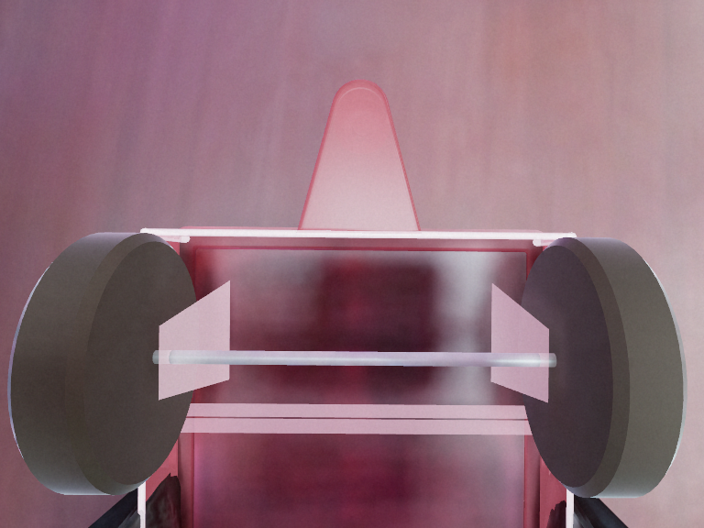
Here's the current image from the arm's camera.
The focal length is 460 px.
From this vantage point, how far off is the red toy carriage @ [249, 404]? -> Approximately 9.4 centimeters
Is the separation between point [258, 22] and the camera under 60 centimeters? Return a boolean. -> True
depth from camera for point [446, 99] -> Approximately 23.6 centimeters
Distance, the red toy carriage @ [249, 404] to point [423, 324]? -> Approximately 3.8 centimeters
Please report the distance between the lens and point [504, 440]. -> Approximately 9.2 centimeters
Which has the larger depth value, point [176, 154] or point [326, 441]? -> Point [176, 154]
In this picture, how far from the camera is point [484, 4]? -> Approximately 24.4 centimeters
